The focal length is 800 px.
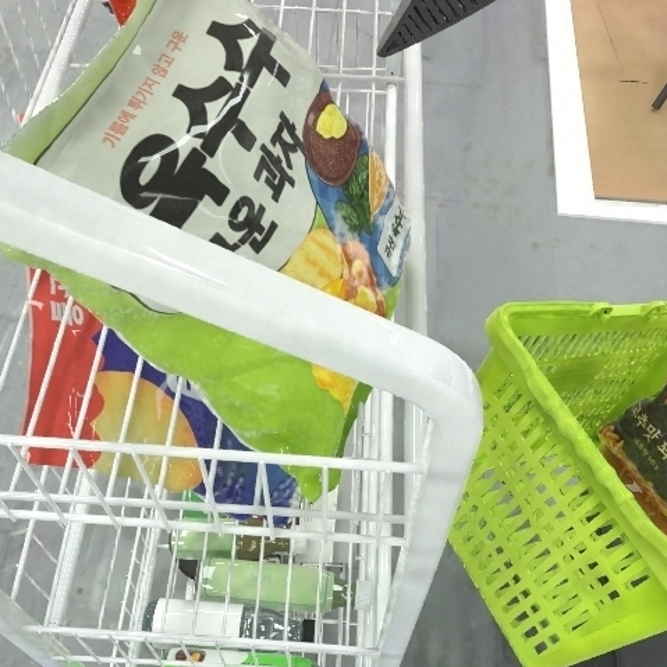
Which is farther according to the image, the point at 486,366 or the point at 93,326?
the point at 486,366

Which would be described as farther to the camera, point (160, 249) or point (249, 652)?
point (249, 652)

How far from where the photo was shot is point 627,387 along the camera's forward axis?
82.5 centimetres

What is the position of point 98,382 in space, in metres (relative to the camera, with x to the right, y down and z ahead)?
(-0.132, 0.027, 0.444)

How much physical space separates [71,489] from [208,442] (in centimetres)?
96.0

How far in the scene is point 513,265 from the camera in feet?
5.416

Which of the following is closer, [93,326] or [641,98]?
[93,326]

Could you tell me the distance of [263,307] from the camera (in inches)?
8.10

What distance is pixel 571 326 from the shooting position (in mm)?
649

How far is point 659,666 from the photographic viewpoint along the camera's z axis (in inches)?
36.78

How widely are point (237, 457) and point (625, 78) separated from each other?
6.462ft

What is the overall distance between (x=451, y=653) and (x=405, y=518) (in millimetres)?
935

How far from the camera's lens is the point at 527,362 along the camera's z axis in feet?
1.795

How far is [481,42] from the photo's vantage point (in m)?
2.074

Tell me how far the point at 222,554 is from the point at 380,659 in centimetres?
40.0

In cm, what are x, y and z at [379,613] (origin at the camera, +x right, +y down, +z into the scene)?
(3.5, 21.6, 61.0)

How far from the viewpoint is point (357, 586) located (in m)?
0.853

